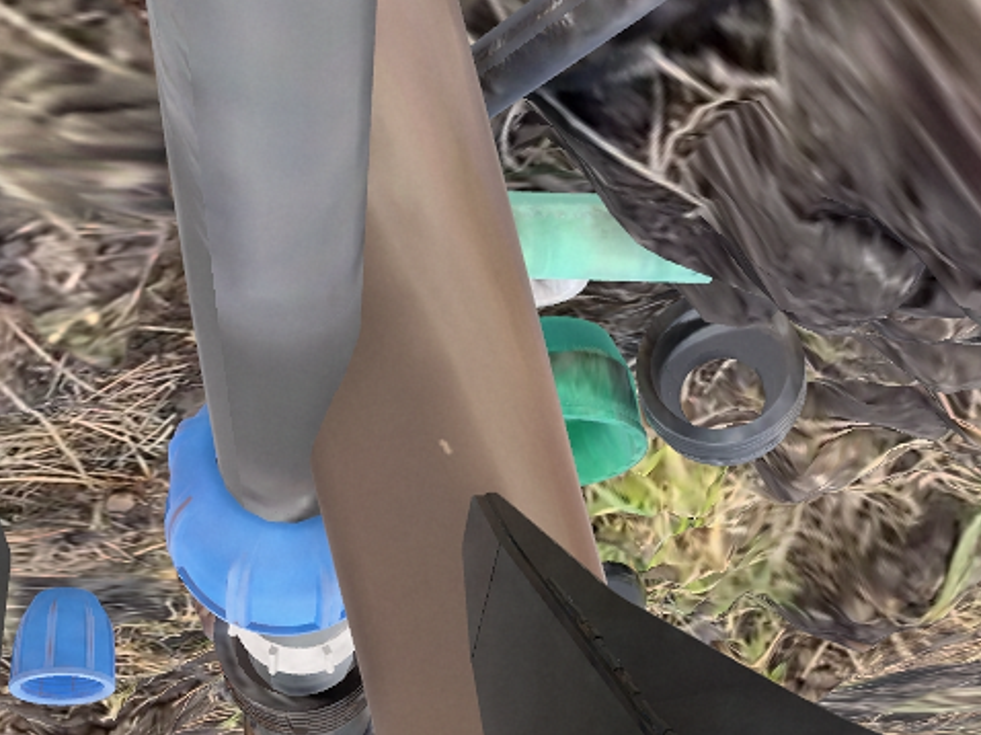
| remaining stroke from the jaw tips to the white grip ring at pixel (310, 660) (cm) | 6.5 |
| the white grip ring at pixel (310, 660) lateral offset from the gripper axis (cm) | right: 0.8 |
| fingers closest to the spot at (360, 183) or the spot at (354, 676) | spot at (360, 183) |
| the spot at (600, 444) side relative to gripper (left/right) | right |
